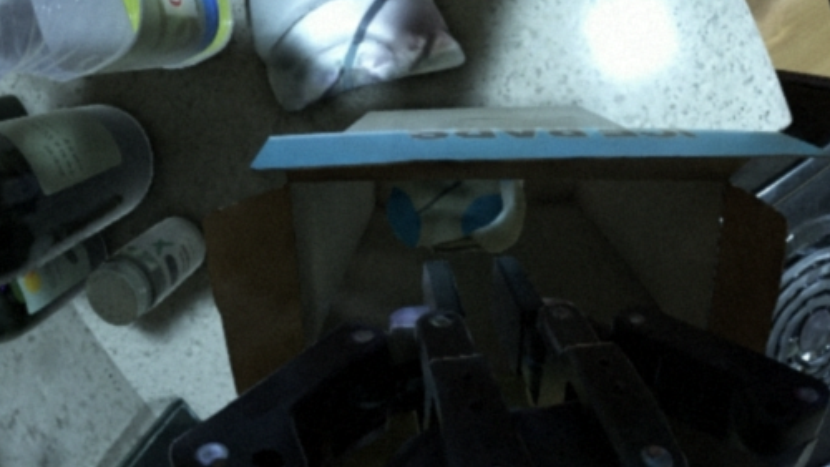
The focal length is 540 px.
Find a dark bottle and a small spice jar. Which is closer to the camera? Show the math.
Dark bottle: at (75, 186), depth ≈ 29.0 cm
Small spice jar: at (165, 251), depth ≈ 34.7 cm
Depths: 29.0 < 34.7
Closer: dark bottle
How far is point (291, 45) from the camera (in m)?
0.334
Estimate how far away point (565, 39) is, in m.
0.334
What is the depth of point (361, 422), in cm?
12.0
